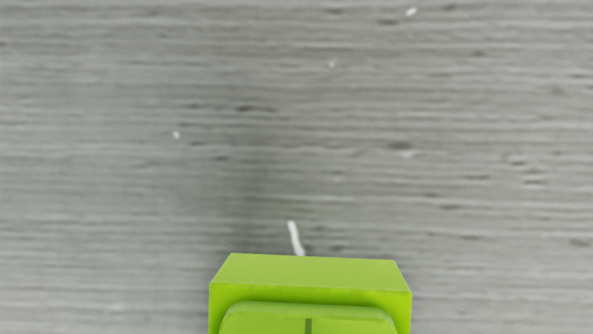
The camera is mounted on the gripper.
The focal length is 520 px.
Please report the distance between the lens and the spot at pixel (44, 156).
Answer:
13.2 centimetres
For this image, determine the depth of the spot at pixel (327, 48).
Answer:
12.8 centimetres
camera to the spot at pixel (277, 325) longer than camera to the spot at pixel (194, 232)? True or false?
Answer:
False
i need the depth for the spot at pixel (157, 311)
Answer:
13.6 centimetres
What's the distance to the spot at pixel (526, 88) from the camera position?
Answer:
12.7 centimetres
